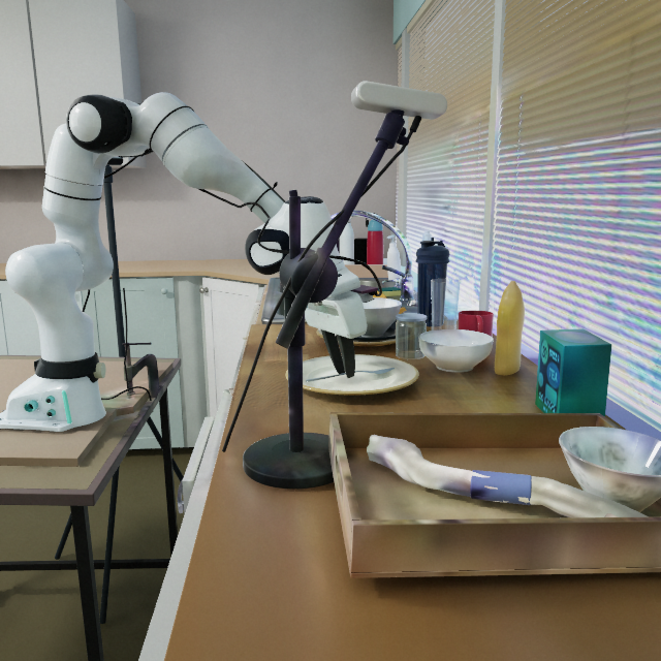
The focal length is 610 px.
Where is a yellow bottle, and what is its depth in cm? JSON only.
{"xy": [505, 318], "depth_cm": 122.0}
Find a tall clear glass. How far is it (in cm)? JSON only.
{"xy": [440, 300], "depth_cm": 154.2}
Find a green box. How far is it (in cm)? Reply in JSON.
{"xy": [576, 382], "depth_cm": 95.5}
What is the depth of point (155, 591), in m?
2.133
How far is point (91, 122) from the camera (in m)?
1.099
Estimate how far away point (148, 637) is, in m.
0.564
